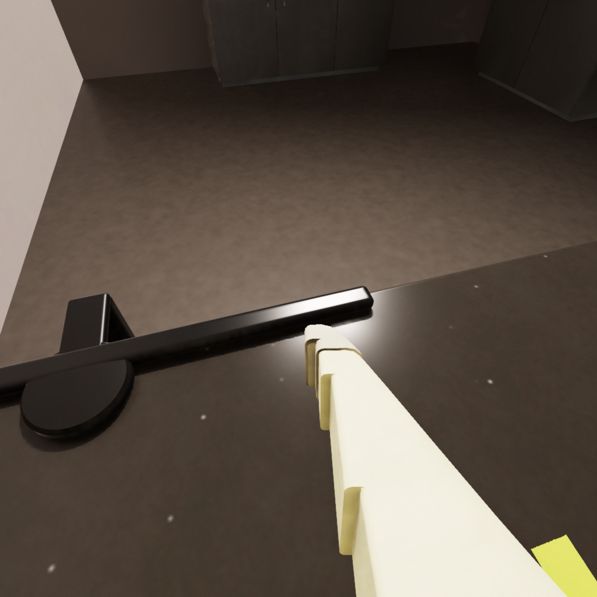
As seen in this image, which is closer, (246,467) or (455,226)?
(246,467)

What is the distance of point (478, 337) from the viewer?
152 millimetres

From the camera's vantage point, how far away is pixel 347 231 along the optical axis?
1372mm

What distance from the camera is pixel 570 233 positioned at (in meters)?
1.352

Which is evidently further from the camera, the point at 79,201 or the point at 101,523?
the point at 79,201

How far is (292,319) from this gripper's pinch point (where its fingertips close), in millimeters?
75

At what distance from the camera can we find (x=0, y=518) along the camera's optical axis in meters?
0.109

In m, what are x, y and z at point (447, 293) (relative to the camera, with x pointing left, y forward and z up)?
(-0.071, 0.169, 0.002)

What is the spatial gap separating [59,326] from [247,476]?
1.193 meters

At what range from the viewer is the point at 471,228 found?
1.379 metres

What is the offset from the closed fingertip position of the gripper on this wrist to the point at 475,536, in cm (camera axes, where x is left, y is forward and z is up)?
(-3.0, -4.2, -1.5)

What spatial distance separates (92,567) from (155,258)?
128.1 centimetres

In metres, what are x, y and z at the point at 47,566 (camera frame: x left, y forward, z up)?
(0.071, 0.101, -0.076)

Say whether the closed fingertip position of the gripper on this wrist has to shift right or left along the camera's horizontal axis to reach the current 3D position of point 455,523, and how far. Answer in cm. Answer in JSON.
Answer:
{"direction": "right", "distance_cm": 2.8}

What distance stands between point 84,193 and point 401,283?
140.1cm

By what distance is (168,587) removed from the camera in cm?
9.8

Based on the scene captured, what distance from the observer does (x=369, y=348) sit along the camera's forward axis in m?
0.149

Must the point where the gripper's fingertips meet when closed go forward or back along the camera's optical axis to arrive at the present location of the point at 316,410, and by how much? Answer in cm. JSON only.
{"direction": "forward", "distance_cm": 5.3}

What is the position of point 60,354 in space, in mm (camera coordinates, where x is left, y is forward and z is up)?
(94, 141, -22)

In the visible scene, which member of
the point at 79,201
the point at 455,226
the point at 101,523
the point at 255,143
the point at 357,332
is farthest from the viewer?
the point at 255,143

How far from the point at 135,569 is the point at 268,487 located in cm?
4.2

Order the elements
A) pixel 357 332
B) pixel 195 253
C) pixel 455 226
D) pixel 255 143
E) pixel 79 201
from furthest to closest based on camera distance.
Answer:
pixel 255 143 → pixel 79 201 → pixel 455 226 → pixel 195 253 → pixel 357 332

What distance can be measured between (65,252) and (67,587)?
1.463 metres

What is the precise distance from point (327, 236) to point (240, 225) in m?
0.349

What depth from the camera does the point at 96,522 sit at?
0.108 m

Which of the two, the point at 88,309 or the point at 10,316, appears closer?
the point at 88,309

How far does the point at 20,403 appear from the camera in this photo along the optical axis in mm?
134
